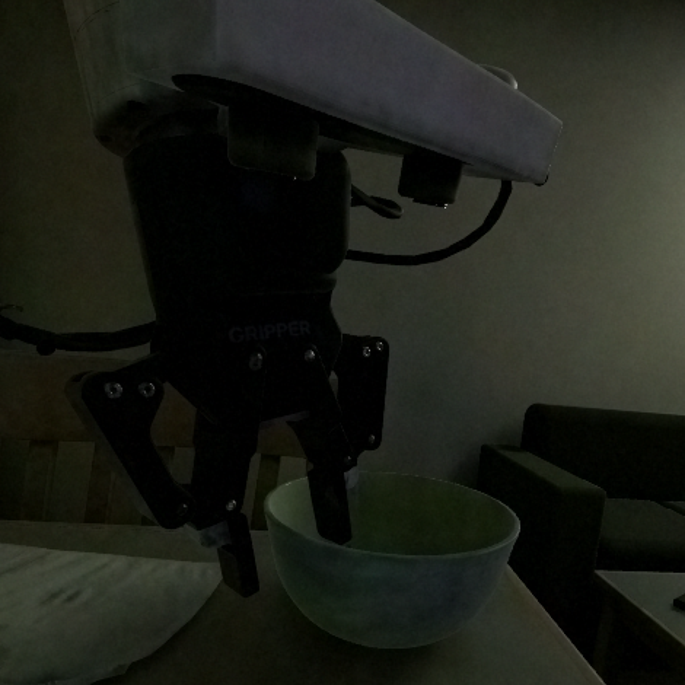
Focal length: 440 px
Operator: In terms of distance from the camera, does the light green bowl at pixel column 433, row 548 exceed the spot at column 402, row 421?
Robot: No
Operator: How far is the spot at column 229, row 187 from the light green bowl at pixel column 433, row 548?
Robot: Approx. 26.0 centimetres
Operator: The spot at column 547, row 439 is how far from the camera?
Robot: Approx. 164.1 centimetres
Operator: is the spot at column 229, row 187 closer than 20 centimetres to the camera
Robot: Yes
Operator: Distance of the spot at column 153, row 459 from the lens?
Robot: Approx. 15.2 centimetres
